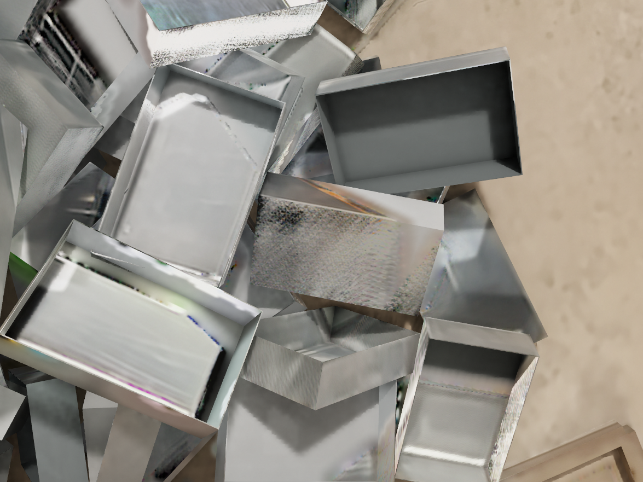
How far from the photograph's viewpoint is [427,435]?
924 millimetres

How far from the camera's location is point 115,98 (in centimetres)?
75.1

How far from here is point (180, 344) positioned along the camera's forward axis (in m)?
0.72

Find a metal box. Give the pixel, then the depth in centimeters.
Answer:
[382, 241], 78.7 centimeters

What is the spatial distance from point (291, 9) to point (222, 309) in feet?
1.05

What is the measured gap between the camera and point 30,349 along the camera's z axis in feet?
2.00

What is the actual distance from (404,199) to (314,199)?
0.10 meters

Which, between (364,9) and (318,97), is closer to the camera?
(318,97)

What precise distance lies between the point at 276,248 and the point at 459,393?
0.30m

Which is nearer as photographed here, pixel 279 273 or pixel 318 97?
pixel 318 97

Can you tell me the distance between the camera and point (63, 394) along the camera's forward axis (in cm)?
79.7

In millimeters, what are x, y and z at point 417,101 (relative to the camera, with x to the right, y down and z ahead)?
(107, -155, 802)

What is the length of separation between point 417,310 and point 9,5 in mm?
541

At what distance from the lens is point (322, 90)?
773mm

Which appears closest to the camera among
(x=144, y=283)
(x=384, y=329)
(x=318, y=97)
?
(x=144, y=283)

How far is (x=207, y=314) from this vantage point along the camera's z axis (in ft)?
2.46

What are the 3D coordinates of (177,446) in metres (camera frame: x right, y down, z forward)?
(-0.178, 0.254, 0.891)

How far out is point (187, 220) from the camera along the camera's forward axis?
0.77 meters
